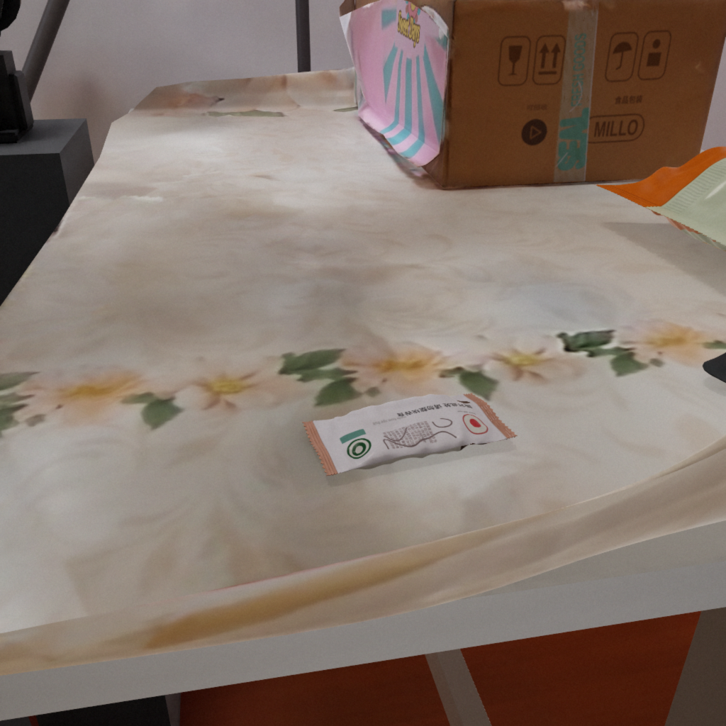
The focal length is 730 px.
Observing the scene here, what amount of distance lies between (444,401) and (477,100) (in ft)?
0.87

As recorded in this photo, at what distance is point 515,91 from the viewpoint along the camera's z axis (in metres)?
0.42

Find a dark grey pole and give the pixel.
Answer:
[47, 23]

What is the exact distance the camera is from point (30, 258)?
1.870ft

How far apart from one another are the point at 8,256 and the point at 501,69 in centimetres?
39.6

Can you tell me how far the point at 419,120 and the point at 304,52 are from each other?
508 millimetres

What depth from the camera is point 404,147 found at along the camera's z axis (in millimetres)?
476

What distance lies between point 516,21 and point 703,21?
11.6 centimetres

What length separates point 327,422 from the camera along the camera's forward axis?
0.21 m

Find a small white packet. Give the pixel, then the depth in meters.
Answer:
(426,418), 0.207 meters

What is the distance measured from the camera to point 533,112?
0.43 meters

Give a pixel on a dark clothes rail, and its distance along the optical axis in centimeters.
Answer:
(305, 63), 91.3 centimeters

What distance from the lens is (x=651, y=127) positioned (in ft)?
1.47

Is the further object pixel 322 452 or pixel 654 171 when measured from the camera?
pixel 654 171

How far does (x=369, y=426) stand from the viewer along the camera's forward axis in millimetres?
205

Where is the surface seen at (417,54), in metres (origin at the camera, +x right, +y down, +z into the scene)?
(0.034, -0.196, 0.461)

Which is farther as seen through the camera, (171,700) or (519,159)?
(171,700)

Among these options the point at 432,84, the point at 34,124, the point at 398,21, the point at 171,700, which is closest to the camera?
the point at 432,84

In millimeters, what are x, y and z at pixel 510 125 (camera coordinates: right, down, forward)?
(87, -141, 431)

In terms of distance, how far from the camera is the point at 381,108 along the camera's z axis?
1.903ft
